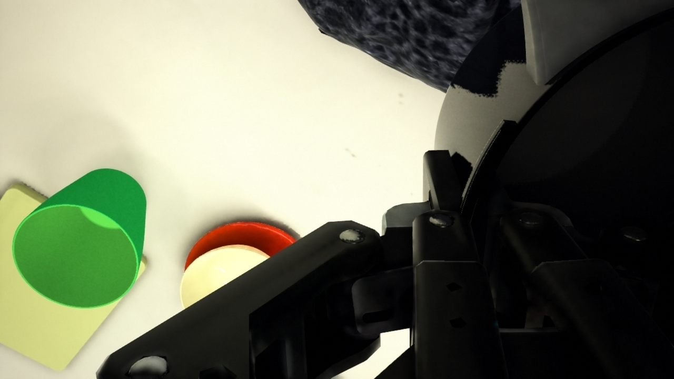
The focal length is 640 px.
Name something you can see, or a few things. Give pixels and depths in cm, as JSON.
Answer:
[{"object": "green cup", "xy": [98, 230], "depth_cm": 47.6}]

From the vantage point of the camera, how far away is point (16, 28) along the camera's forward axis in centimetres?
41.4

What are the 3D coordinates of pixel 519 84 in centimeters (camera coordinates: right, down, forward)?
(4.0, -2.3, 14.0)

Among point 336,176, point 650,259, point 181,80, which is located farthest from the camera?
point 336,176

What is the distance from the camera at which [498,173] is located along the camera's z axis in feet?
0.718

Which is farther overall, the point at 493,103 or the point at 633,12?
the point at 493,103

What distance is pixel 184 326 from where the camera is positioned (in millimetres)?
99

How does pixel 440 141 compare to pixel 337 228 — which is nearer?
pixel 337 228

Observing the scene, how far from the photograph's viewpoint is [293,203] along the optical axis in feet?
1.573

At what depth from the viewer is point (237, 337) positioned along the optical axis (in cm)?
9.6

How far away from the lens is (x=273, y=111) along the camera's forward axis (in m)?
0.446

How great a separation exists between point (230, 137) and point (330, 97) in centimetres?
7.7

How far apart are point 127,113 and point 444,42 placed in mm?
233

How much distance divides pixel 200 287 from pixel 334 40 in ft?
0.689

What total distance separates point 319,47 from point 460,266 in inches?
13.40

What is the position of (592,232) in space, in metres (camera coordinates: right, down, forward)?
(0.091, 0.015, 0.228)

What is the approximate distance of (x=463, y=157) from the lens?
15.5 centimetres

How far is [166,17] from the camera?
0.415 metres
